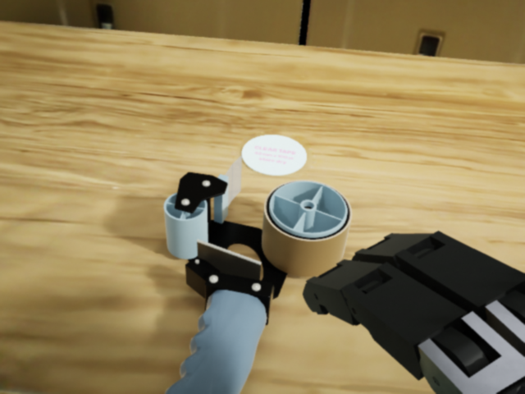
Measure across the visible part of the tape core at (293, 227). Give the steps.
True size ≈ 7.7 cm
Edge pixels: (262, 225), (348, 231)
Size in pixels = √((348 − 262)² + (231 − 225)²) = 86 px
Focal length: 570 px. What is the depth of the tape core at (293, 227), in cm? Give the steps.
Distance = focal length × true size / size in pixels = 570 × 7.7 / 86 = 51.0 cm
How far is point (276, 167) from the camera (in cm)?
64.0
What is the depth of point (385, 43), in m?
1.35
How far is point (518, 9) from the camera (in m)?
1.26
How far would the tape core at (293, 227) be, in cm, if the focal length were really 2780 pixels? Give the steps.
Distance = focal length × true size / size in pixels = 2780 × 7.7 / 86 = 248.9 cm
